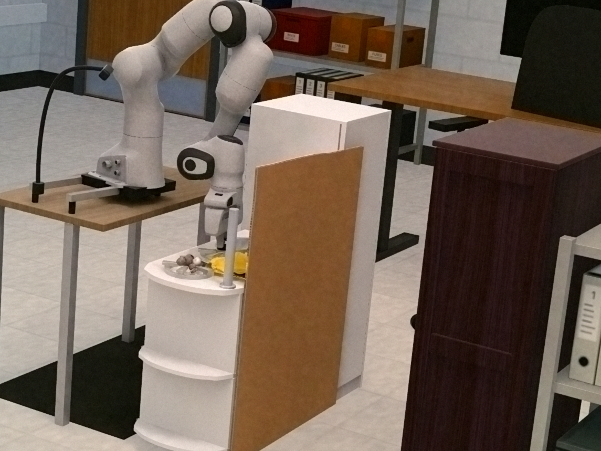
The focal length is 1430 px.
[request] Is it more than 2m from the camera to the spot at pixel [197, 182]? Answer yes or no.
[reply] Yes.
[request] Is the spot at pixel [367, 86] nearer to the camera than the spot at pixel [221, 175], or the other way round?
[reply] The spot at pixel [221, 175].
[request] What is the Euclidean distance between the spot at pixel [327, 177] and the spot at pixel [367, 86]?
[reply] 1.53m.
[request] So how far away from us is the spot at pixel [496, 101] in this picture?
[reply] 5.31m.
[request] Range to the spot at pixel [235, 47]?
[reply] 3.69m.
